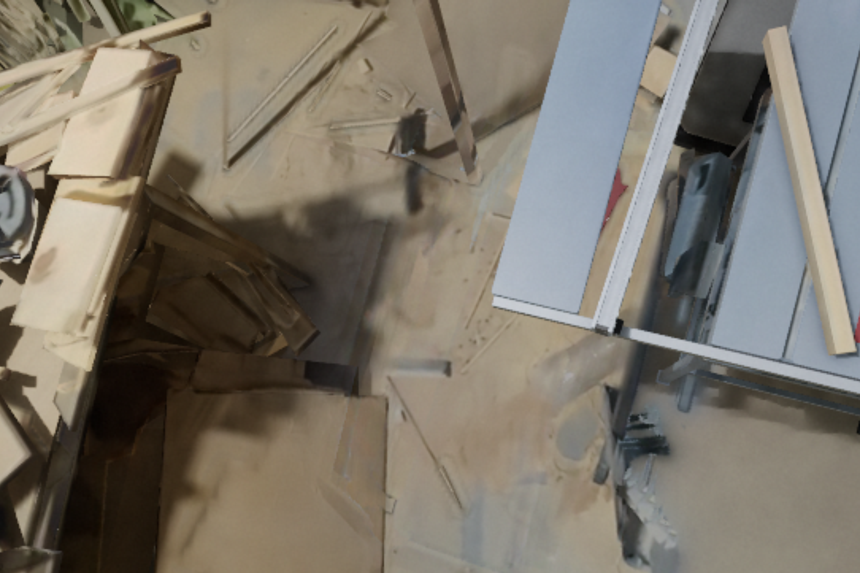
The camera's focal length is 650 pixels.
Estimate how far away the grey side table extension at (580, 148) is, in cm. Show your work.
Real size: about 13.3 cm
Opposite edges: (533, 136), (620, 159)
Size in the image = sqrt((620 - 533)^2 + (159 - 136)^2) = 90 px
Depth = focal length * real size / size in the image = 650 * 13.3 / 90 = 96.1 cm
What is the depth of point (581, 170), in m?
0.971
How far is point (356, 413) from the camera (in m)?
1.822
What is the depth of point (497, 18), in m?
1.590
